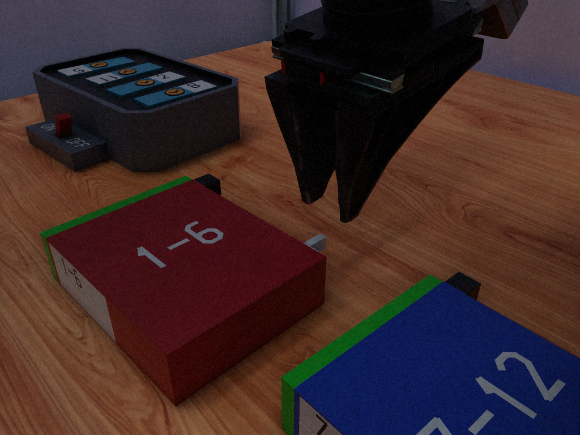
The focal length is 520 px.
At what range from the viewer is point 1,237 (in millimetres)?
382

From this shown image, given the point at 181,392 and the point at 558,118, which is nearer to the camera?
the point at 181,392

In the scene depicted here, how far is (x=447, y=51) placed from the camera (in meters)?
0.288

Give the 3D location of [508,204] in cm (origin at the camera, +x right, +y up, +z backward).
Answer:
(17.7, 1.1, -42.3)

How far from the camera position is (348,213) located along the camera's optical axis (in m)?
0.298

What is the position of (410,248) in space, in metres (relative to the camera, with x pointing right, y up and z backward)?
(0.086, -0.022, -0.371)

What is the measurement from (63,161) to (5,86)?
1.039 ft

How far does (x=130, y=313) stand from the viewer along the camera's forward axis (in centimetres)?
26.1

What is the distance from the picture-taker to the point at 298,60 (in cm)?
26.1

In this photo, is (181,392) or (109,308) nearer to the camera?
(181,392)

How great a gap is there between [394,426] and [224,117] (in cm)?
36.0

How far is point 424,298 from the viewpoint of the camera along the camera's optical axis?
10.67 inches

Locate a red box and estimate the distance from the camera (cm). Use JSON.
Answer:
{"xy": [141, 266], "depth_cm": 29.4}

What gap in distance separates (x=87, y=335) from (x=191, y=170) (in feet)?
0.681

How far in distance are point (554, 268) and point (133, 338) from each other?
27.2 cm

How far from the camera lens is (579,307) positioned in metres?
0.320

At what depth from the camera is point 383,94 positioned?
0.243 meters

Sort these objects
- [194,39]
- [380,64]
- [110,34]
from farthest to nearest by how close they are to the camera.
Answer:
[194,39], [110,34], [380,64]
